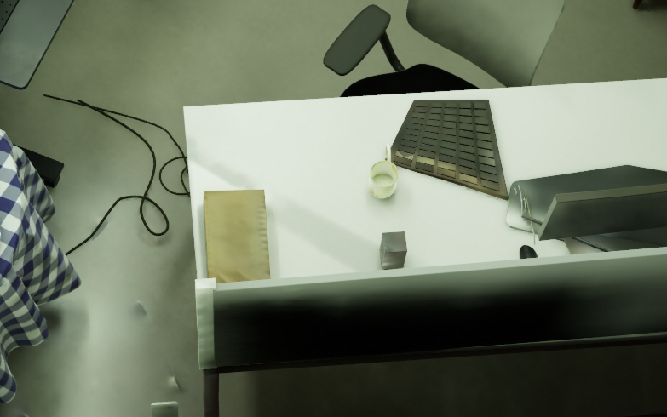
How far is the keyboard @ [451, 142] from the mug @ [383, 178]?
They're about 0.22 meters apart.
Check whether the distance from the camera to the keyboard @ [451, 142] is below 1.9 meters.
Nope
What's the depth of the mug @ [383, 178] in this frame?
The mug @ [383, 178] sits about 4.59 meters away.
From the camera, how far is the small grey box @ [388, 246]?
4.39 meters or so.
